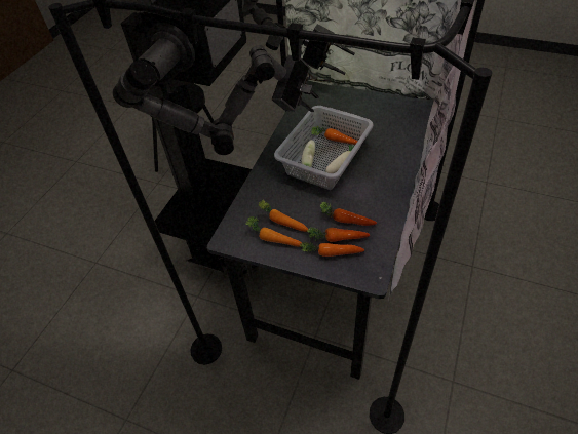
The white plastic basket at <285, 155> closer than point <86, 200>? yes
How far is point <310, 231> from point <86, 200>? Approximately 1.75 m.
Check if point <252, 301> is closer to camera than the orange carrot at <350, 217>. no
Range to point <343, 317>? It's about 2.19 m away.
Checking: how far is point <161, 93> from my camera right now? That's 1.75 m.
